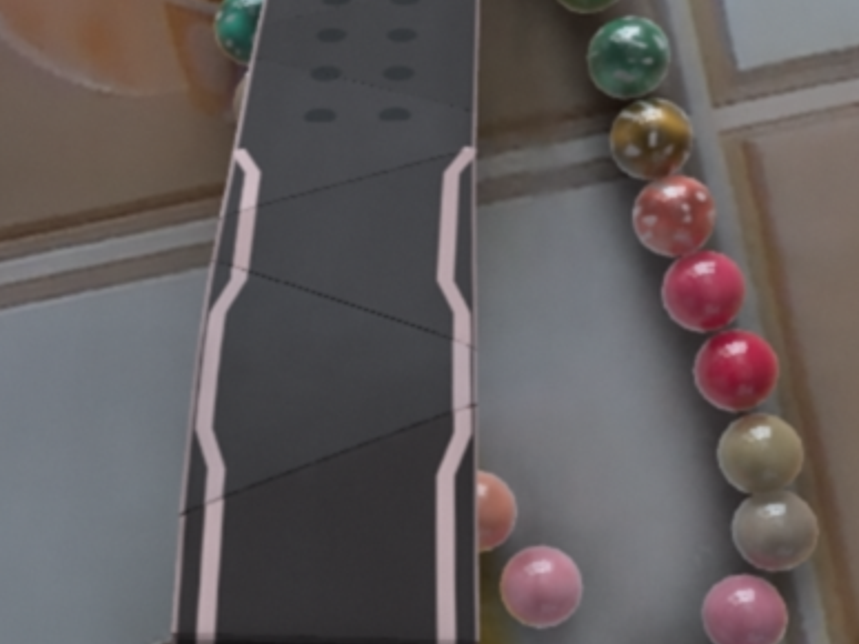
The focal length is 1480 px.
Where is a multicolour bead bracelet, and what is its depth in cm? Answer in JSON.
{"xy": [702, 285], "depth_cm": 16.6}
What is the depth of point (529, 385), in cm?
17.8
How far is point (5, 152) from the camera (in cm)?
18.1
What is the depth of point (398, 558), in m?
0.101
